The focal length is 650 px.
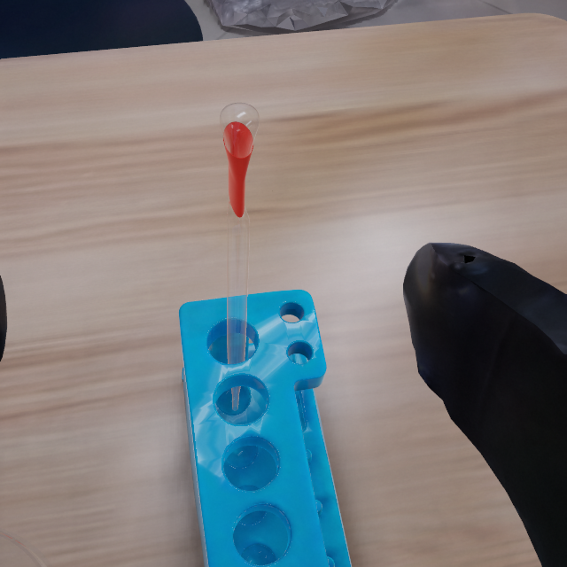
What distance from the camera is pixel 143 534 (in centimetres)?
26.8

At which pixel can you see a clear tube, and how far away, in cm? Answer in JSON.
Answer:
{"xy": [237, 122], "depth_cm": 16.0}

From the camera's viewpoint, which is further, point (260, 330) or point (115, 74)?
point (115, 74)

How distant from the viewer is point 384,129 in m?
0.391

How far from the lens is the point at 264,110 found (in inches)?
15.56

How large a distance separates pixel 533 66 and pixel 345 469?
0.974 feet

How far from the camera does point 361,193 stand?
0.365 m

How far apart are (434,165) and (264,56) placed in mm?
133

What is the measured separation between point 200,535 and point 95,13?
2.684 feet

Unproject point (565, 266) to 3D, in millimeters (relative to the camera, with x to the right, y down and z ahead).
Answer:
(150, -9, 346)

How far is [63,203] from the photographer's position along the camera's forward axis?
0.353m

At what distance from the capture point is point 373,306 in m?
0.328

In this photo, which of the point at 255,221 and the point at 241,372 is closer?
the point at 241,372

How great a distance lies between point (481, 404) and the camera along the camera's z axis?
0.323 feet

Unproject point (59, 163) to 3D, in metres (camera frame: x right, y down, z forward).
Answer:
(-0.126, -0.067, 0.367)

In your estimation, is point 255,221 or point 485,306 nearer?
point 485,306

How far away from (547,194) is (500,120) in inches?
2.33

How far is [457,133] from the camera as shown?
39.3 centimetres
